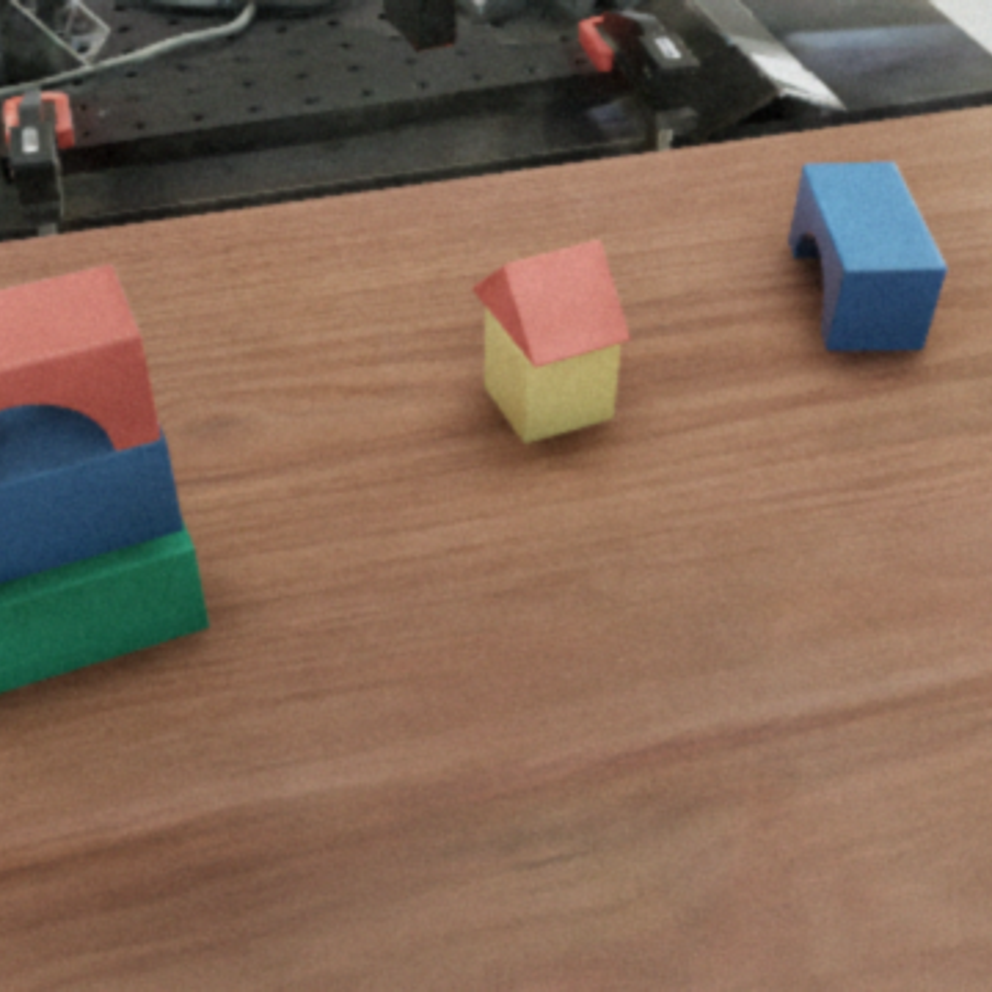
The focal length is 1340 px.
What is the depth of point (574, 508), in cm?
35.7
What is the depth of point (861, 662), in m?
0.314
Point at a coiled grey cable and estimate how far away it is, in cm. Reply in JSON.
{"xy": [9, 92], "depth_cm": 61.4}
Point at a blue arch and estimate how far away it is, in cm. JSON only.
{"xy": [888, 252], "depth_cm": 38.3}
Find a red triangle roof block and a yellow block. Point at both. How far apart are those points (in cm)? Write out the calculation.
Red triangle roof block: pixel (524, 301), depth ≈ 35.3 cm
Yellow block: pixel (524, 403), depth ≈ 36.6 cm
Offset across the image ≈ 2.6 cm
Depth offset = 36.6 - 35.3 = 1.3 cm
Total distance = √(offset across the image² + depth offset²) = √(2.6² + 1.3²) = 2.9 cm
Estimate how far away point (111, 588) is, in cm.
31.1
